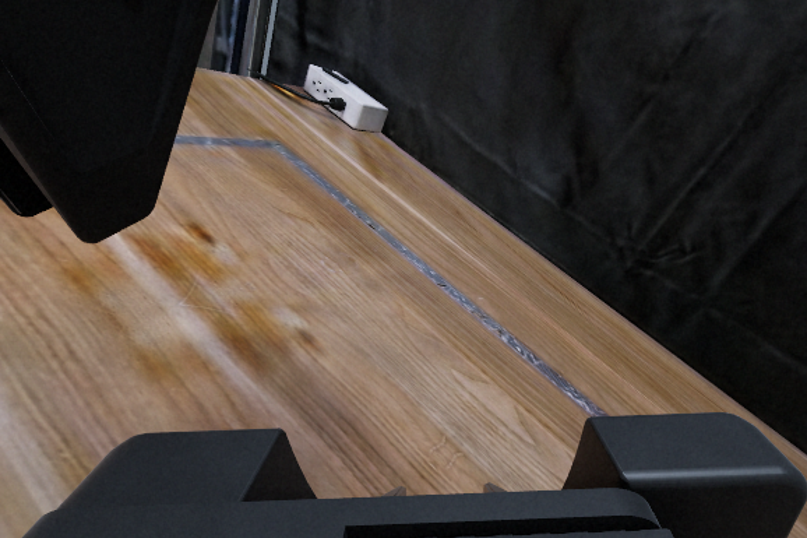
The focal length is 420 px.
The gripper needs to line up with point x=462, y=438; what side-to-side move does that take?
0.6 inches to the right
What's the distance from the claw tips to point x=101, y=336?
approximately 9.2 inches
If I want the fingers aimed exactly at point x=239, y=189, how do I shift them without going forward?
8.0 inches to the left, 1.8 inches up
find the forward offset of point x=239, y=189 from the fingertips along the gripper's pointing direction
approximately 13.5 inches
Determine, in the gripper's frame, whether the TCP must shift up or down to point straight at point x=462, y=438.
down
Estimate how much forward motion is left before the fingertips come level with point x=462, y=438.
approximately 5.3 inches
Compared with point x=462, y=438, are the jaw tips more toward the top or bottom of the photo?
bottom
